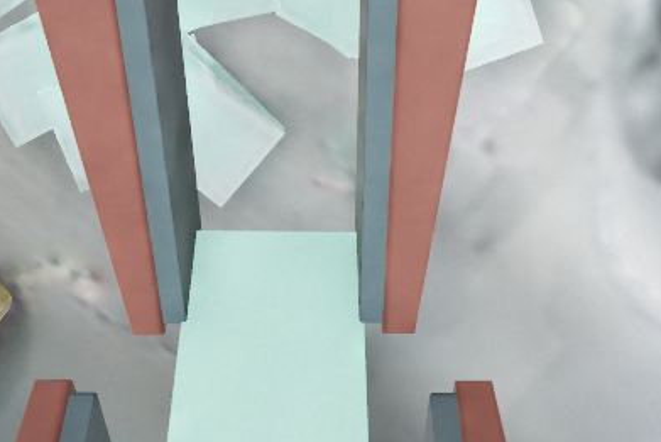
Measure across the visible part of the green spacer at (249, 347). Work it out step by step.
True size ≈ 2.4 cm
Opposite edges: (177, 347), (365, 349)
Apparent size = √((365 - 177)² + (349 - 347)²) = 188 px
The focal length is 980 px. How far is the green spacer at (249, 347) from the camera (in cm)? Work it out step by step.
Distance from the camera = focal length · true size / apparent size = 980 · 2.4 / 188 = 12.5 cm
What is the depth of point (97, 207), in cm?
11.4
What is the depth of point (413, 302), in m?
0.124
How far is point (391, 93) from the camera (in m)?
0.105
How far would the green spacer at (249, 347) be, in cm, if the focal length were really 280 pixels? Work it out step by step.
Distance from the camera = focal length · true size / apparent size = 280 · 2.4 / 188 = 3.6 cm
